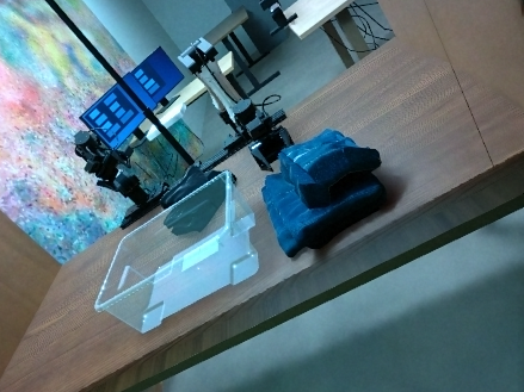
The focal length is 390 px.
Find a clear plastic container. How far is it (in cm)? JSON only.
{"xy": [215, 229], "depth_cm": 106.6}
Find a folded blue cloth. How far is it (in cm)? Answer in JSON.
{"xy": [321, 161], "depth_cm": 71.6}
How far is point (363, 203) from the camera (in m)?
0.719
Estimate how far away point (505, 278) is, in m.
1.271
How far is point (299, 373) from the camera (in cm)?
150.4
